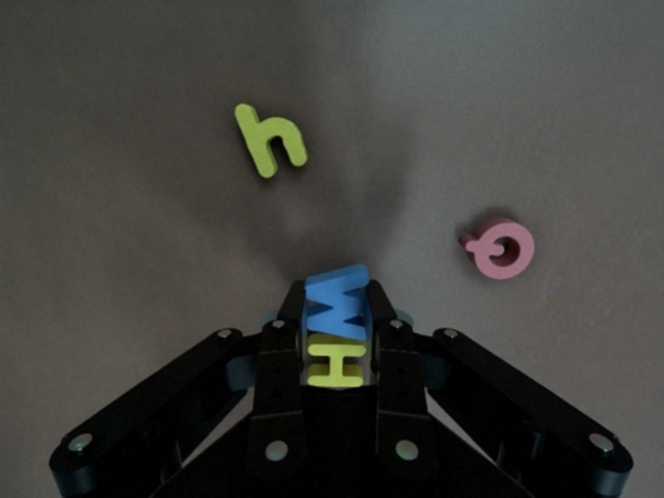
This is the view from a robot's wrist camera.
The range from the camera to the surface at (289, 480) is 6.2 cm.
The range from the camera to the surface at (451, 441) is 7.8 cm.
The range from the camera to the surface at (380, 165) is 16.2 cm.
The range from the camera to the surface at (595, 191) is 16.8 cm.
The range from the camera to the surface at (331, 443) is 7.7 cm.
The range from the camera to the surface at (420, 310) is 19.1 cm.
